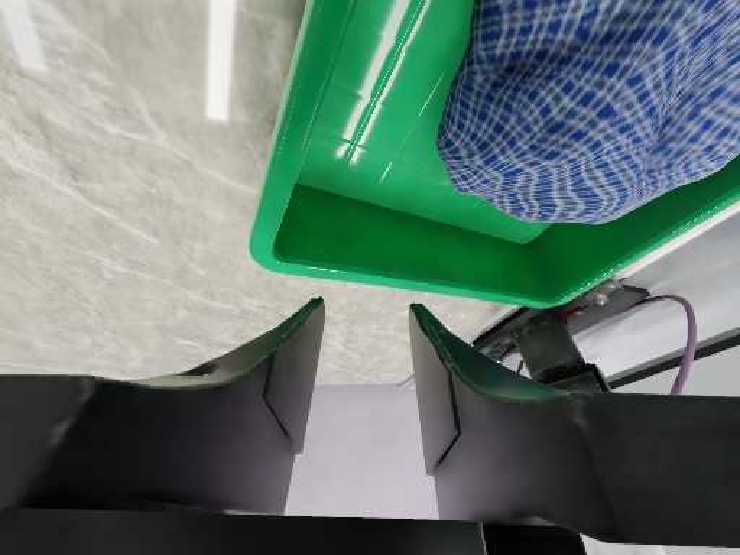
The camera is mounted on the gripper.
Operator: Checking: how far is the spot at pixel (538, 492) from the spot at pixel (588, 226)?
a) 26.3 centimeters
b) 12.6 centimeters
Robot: a
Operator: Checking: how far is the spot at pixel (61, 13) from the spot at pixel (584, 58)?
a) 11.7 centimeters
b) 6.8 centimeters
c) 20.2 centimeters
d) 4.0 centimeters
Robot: c
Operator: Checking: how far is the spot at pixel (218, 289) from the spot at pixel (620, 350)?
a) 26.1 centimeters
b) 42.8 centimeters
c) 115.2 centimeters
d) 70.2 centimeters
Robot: d
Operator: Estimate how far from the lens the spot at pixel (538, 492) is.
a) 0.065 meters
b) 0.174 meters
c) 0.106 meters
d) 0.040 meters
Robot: d
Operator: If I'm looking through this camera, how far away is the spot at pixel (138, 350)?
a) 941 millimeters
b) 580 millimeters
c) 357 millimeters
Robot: c
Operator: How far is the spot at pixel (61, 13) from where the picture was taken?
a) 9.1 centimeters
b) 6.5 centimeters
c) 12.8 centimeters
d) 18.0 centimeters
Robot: c
